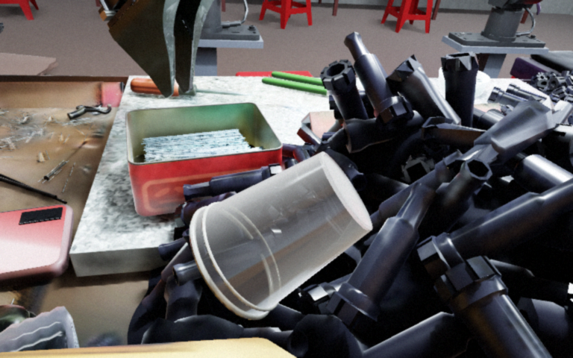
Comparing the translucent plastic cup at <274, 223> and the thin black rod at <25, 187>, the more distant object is the thin black rod.
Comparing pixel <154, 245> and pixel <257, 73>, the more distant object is pixel <257, 73>.
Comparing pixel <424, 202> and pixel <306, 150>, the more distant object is pixel <306, 150>.
